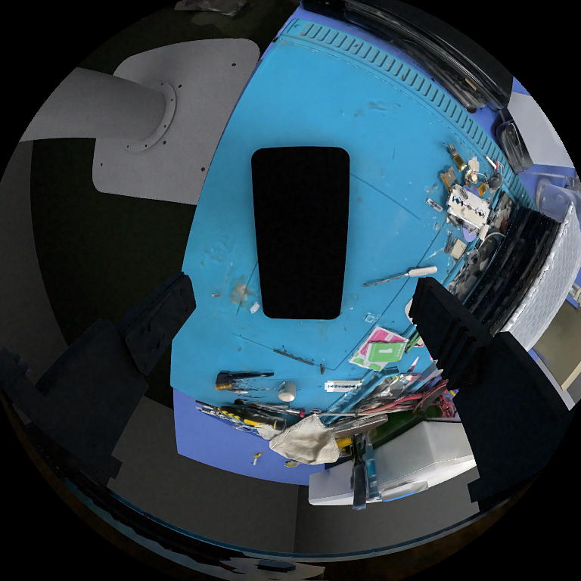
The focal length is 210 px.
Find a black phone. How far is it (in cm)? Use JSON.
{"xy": [297, 193], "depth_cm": 12.3}
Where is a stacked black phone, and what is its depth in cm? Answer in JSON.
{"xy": [488, 320], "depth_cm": 11.8}
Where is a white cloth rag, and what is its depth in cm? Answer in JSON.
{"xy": [288, 444], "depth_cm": 23.1}
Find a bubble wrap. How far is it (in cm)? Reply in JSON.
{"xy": [524, 330], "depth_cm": 9.2}
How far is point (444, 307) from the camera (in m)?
0.049
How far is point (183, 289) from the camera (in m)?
0.069
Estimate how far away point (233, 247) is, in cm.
15.1
